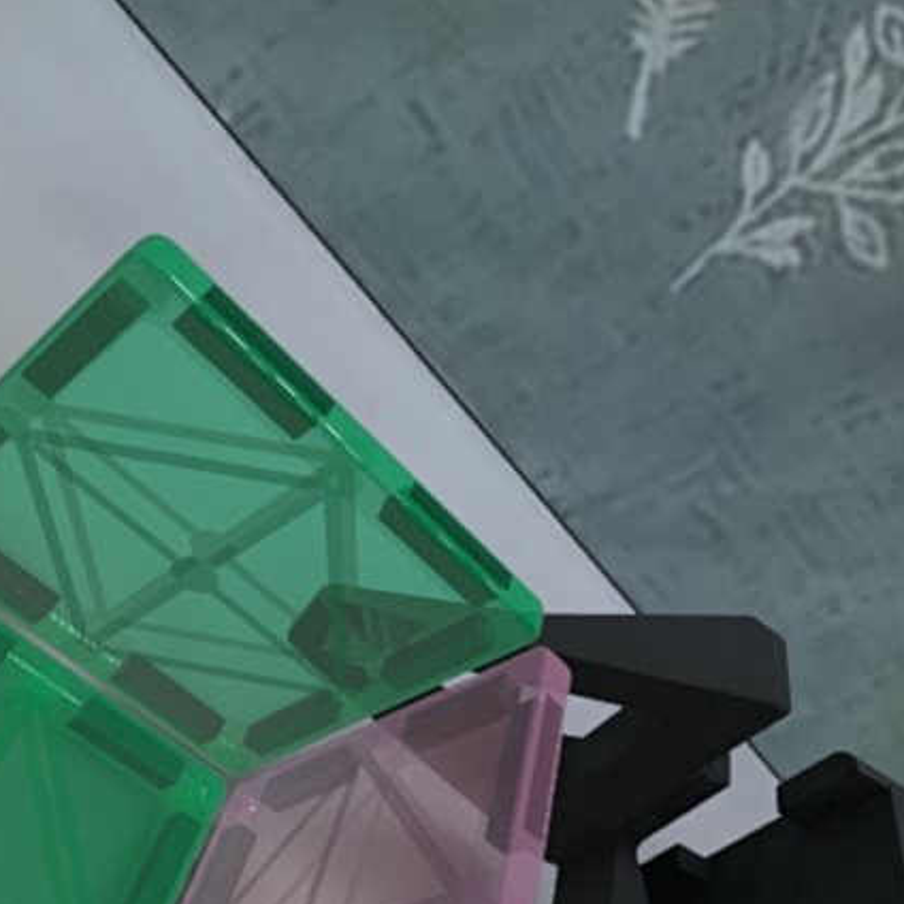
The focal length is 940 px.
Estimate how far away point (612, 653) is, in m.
0.150
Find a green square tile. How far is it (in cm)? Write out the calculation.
Position in the image: (148, 485)
Edges: (10, 367), (368, 718)
Apparent span = √((368 − 10)² + (718 − 367)²) = 501 px
Physical span ≈ 7.4 cm
Depth = focal length × physical span / apparent span = 940 × 7.4 / 501 = 13.9 cm
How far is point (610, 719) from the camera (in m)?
0.172
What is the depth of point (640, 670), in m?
0.148
